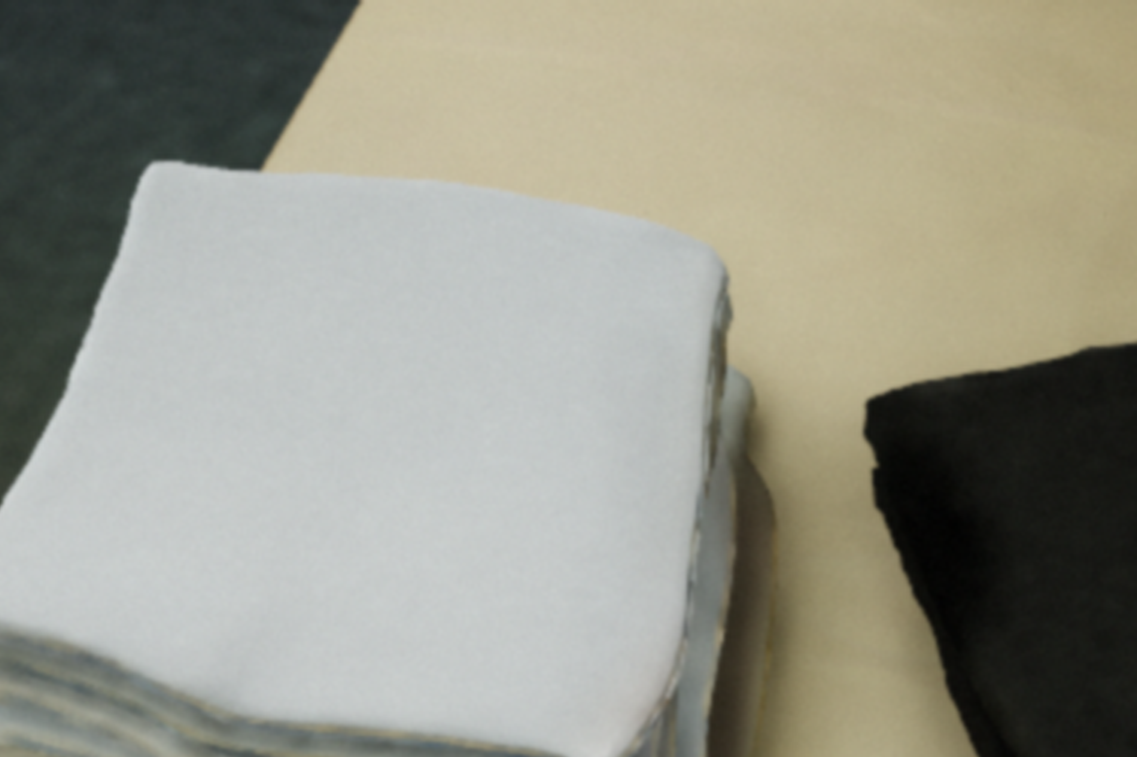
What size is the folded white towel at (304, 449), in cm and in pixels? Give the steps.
Physical size ≈ 14.9 cm
Edges: (55, 413), (702, 507)
Apparent size = sqrt((702 - 55)^2 + (507 - 413)^2) = 654 px
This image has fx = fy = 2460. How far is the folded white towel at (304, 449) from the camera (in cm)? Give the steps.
Depth = focal length * physical size / apparent size = 2460 * 14.9 / 654 = 56.0 cm
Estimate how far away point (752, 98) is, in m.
0.712
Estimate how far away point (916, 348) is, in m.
0.643
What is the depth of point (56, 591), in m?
0.507
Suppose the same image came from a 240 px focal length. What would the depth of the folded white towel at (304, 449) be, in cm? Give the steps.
Depth = focal length * physical size / apparent size = 240 * 14.9 / 654 = 5.5 cm
